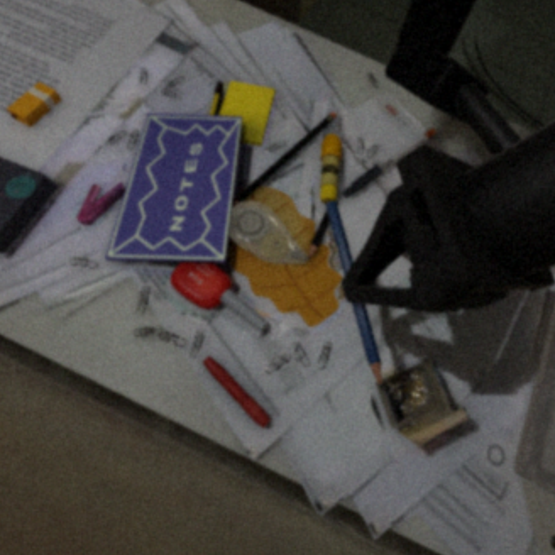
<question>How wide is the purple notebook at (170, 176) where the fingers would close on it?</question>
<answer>9.8 centimeters</answer>
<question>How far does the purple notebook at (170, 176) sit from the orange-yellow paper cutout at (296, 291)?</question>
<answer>15.7 centimeters</answer>
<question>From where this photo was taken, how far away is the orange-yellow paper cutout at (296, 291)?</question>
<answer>34.9 centimeters</answer>
